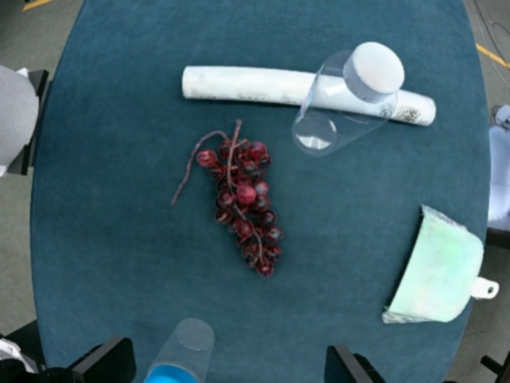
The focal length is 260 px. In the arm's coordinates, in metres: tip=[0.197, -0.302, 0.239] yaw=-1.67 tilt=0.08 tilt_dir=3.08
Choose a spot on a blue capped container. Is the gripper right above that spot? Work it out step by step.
Blue capped container: at (183, 353)
Going straight down, the gripper lands at: (243, 260)
Offset right in the image ~ -0.055 m
Offset up in the image ~ -0.075 m
Image right, in the arm's axes = (cos(yaw), sin(yaw)) = (cos(-1.67), sin(-1.67)) = (-0.099, -0.995)
Image up, in the arm's axes = (-sin(yaw), cos(yaw)) = (0.995, -0.099)
Move = offset right * image right + offset up * image up = -0.055 * (-0.099, -0.995) + (-0.075) * (0.995, -0.099) = (-0.069, 0.062) m
Goal = tip + move = (0.197, -0.302) + (-0.069, 0.062) = (0.128, -0.240) m
Length of the move = sqrt((-0.069)**2 + 0.062**2) = 0.093 m
Lined up (within 0.02 m)? 0.093 >= 0.02, so no
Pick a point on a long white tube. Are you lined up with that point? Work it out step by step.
Long white tube: at (253, 81)
Going straight down, the gripper lands at: (243, 260)
Offset right in the image ~ 0.012 m
Offset up in the image ~ 0.194 m
Image right, in the arm's axes = (cos(yaw), sin(yaw)) = (cos(-1.67), sin(-1.67)) = (-0.099, -0.995)
Image up, in the arm's axes = (-sin(yaw), cos(yaw)) = (0.995, -0.099)
Move = offset right * image right + offset up * image up = 0.012 * (-0.099, -0.995) + 0.194 * (0.995, -0.099) = (0.192, -0.031) m
Goal = tip + move = (0.197, -0.302) + (0.192, -0.031) = (0.389, -0.333) m
Length of the move = sqrt(0.192**2 + (-0.031)**2) = 0.194 m
Lined up (within 0.02 m)? 0.194 >= 0.02, so no
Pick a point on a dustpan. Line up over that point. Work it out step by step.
Dustpan: at (433, 277)
Going straight down, the gripper lands at: (243, 260)
Offset right in the image ~ 0.243 m
Offset up in the image ~ -0.033 m
Image right, in the arm's axes = (cos(yaw), sin(yaw)) = (cos(-1.67), sin(-1.67)) = (-0.099, -0.995)
Image up, in the arm's axes = (-sin(yaw), cos(yaw)) = (0.995, -0.099)
Move = offset right * image right + offset up * image up = 0.243 * (-0.099, -0.995) + (-0.033) * (0.995, -0.099) = (-0.057, -0.239) m
Goal = tip + move = (0.197, -0.302) + (-0.057, -0.239) = (0.140, -0.541) m
Length of the move = sqrt((-0.057)**2 + (-0.239)**2) = 0.246 m
Lined up to begin with (within 0.02 m)? 0.246 >= 0.02, so no
